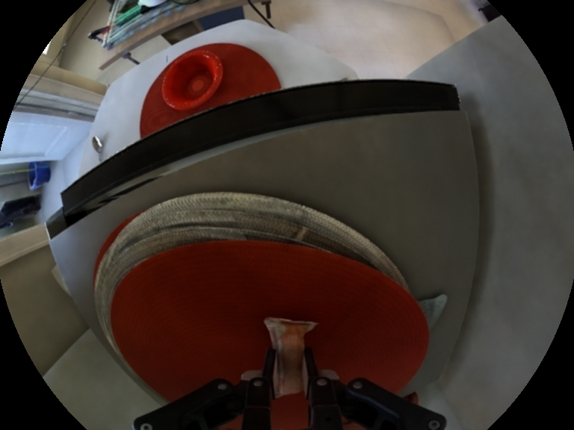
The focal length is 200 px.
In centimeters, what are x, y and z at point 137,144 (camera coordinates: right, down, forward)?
(-12.9, -6.1, 13.4)

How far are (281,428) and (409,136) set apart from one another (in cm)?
42.9

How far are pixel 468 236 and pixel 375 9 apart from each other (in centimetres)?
182.8

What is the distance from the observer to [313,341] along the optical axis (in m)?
0.15

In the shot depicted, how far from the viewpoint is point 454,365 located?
19.5 cm

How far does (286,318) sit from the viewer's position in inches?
5.61

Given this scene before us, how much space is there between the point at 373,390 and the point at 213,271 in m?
0.12

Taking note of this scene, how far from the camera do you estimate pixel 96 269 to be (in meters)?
0.15

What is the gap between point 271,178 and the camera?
0.13 meters

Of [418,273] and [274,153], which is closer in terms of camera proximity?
[274,153]

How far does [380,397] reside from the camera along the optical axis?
0.200 feet

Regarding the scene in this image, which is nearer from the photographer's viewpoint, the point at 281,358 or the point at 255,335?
the point at 281,358

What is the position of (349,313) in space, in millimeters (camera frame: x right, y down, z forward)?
(49, 77, 141)

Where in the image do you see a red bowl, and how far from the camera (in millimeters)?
(184,95), 378 millimeters

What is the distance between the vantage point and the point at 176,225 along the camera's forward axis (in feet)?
0.43

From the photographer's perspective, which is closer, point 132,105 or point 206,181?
point 206,181

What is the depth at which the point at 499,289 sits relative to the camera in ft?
0.44

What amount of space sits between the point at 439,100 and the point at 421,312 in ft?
0.62
